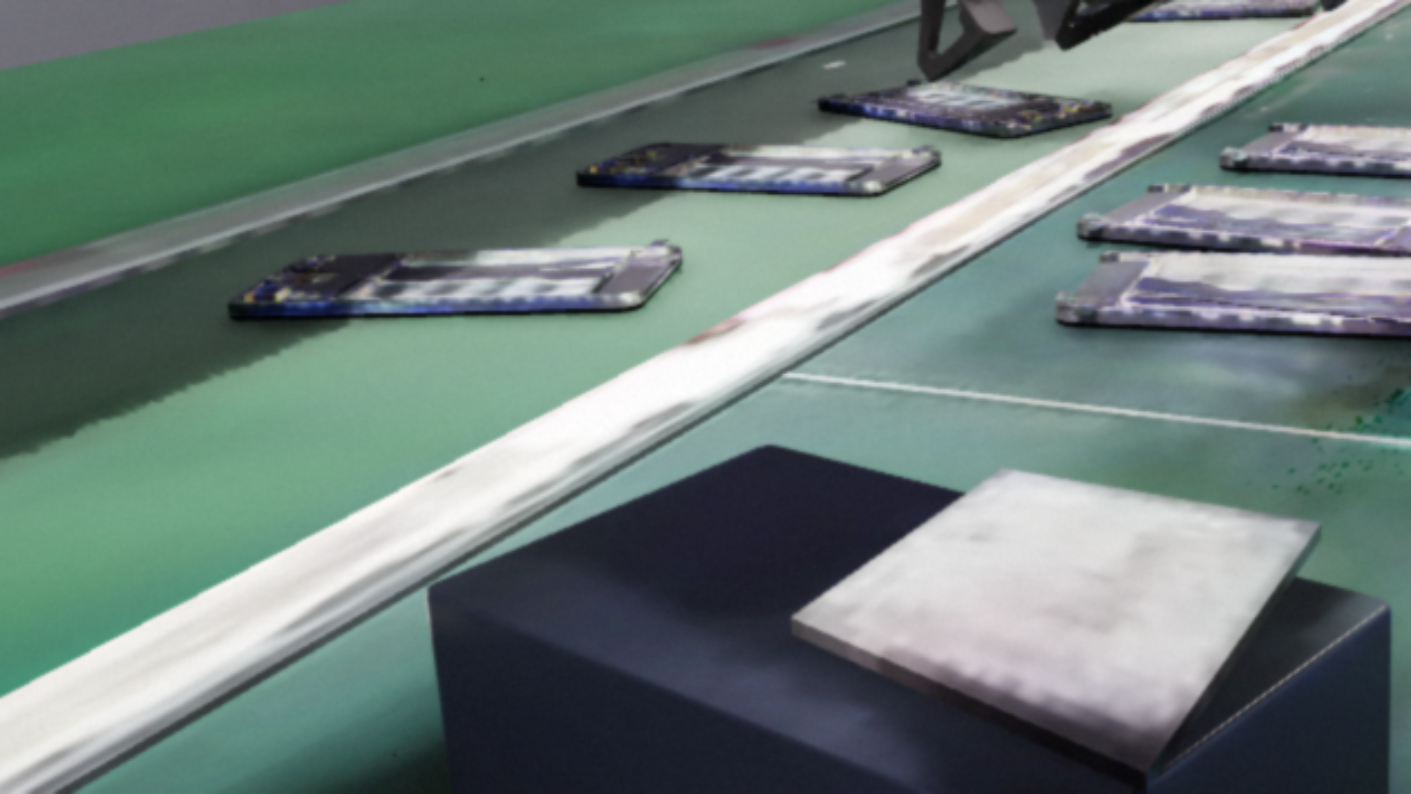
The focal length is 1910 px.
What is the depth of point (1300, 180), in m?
0.803
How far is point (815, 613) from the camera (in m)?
0.313
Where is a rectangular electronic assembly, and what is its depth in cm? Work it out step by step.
Pixel: (376, 278)
Edges: (239, 294), (672, 274)
Apparent span = sqrt((672 - 239)^2 + (294 - 274)^2) = 433 px
True span: about 16.7 cm
Distance = focal length * true span / apparent span = 1910 * 16.7 / 433 = 73.7 cm
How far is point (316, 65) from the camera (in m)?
1.443
